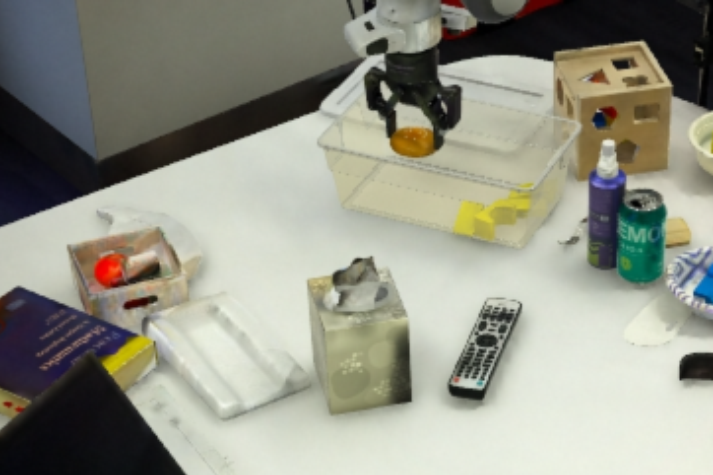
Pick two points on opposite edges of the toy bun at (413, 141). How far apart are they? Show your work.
Actual size ≈ 6.1 cm
Edges: (389, 141), (432, 141)
Size in the image = 432 - 389 = 43 px
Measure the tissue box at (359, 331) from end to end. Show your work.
Actual size ≈ 18.0 cm
Edges: (348, 266), (372, 407)
Size in the image = √((372 - 348)² + (407 - 266)²) = 143 px
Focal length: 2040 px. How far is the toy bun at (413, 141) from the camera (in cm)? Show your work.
Depth = focal length × actual size / size in the image = 2040 × 6.1 / 43 = 289.4 cm
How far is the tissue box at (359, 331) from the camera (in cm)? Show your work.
Depth = focal length × actual size / size in the image = 2040 × 18.0 / 143 = 256.8 cm
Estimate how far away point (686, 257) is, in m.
2.75
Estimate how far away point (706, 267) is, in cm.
276.7
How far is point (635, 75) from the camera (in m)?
2.96
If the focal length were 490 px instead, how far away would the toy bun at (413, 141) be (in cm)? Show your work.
Depth = focal length × actual size / size in the image = 490 × 6.1 / 43 = 69.5 cm
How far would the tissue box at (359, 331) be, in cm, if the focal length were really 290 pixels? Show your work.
Depth = focal length × actual size / size in the image = 290 × 18.0 / 143 = 36.5 cm
